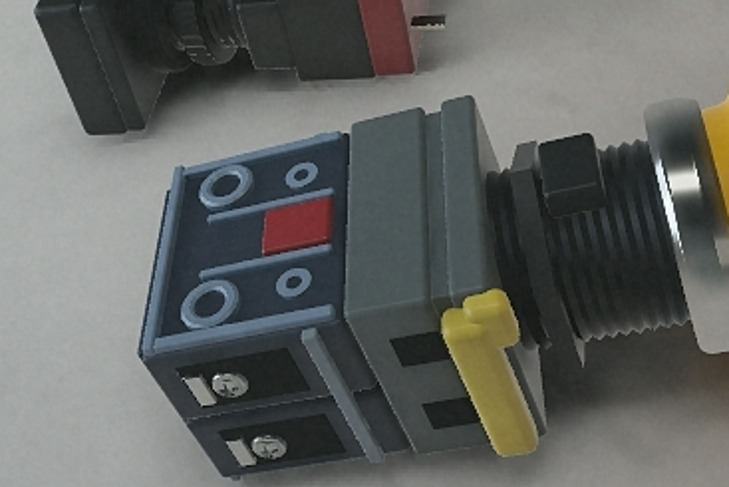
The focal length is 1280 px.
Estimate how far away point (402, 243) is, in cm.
14.1
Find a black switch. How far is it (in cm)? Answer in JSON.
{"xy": [147, 12], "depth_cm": 21.2}
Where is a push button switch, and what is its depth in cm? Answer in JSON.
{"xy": [281, 311], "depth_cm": 14.3}
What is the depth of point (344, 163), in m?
0.157
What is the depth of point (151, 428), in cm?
17.3
